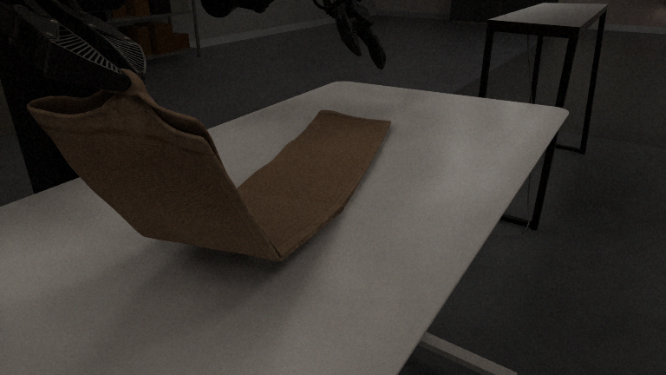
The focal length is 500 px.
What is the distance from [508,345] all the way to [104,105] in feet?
4.914

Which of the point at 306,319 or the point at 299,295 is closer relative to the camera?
the point at 306,319

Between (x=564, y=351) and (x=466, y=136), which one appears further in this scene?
(x=564, y=351)

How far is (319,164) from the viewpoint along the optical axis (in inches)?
31.32

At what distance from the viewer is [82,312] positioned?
0.480m

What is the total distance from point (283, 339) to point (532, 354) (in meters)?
1.308

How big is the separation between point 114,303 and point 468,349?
1279 millimetres

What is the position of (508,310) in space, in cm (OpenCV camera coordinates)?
(60.3, 42.1, 170.1)

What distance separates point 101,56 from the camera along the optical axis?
0.338 m

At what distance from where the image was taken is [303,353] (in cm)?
42.5

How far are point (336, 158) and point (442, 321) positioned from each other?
103.2cm

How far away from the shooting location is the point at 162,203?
42.6 centimetres

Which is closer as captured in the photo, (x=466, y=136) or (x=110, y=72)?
(x=110, y=72)

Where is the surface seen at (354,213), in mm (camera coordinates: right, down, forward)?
(28, 35, 657)

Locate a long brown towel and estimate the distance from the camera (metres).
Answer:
[153,181], 0.394 metres

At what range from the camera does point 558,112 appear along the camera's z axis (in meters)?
1.072

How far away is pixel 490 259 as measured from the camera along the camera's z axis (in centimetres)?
198.9

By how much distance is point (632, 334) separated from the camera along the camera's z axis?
1.592 metres
